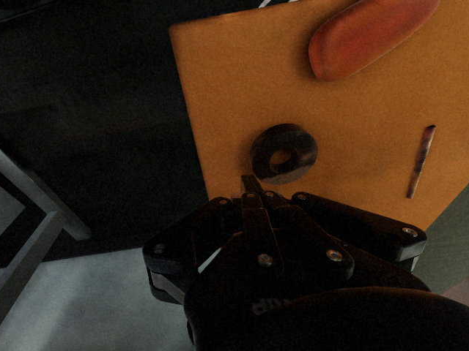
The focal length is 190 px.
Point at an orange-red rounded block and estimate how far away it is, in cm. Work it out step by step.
Position in the image: (338, 55)
Edge pixels: (354, 3), (387, 52)
Apparent span = √((387 − 354)² + (52 − 3)²) = 59 px
True span ≈ 4.7 cm
Depth = focal length × true span / apparent span = 190 × 4.7 / 59 = 15.1 cm
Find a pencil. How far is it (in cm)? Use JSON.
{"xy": [425, 142], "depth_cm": 23.6}
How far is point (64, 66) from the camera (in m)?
0.634
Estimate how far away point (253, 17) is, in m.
0.152
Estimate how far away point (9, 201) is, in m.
0.899
